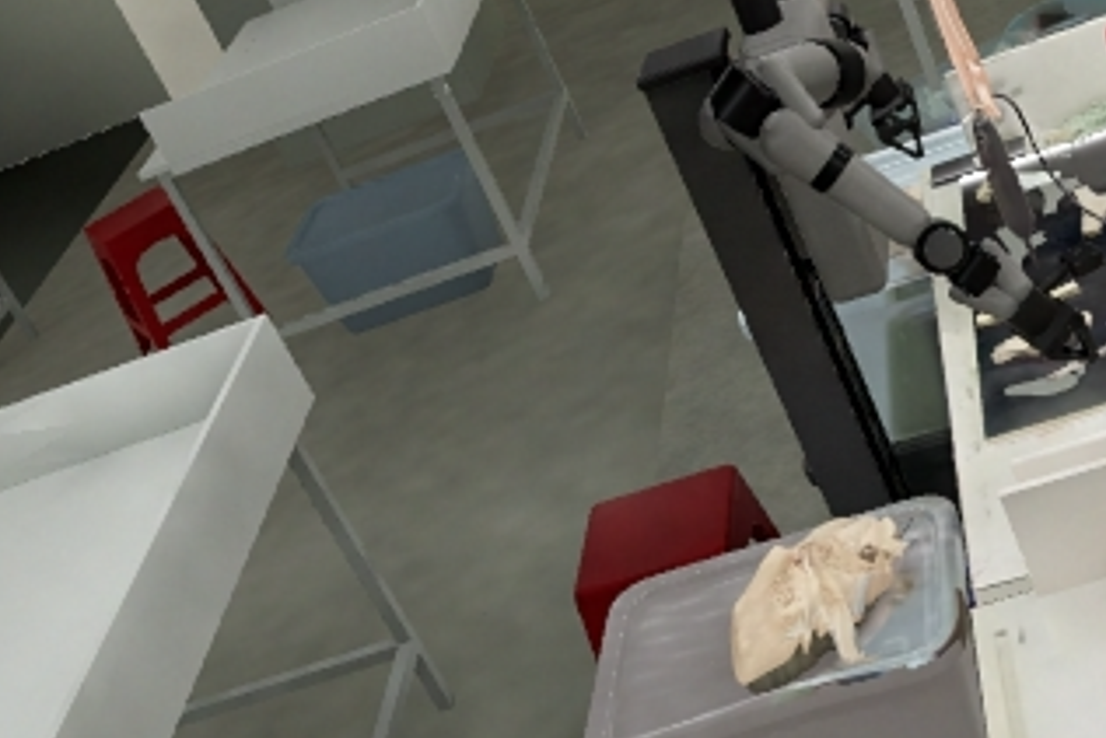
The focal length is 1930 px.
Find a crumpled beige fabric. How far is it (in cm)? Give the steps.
Pixel: (827, 603)
Opposite edges: (732, 625), (892, 580)
Size in pixels = √((892 − 732)² + (625 − 580)²) = 166 px
Real size ≈ 21.8 cm
Distance = focal length × real size / size in pixels = 1930 × 21.8 / 166 = 253.5 cm
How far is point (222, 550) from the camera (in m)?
3.044
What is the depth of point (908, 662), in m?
2.383
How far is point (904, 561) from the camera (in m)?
2.617
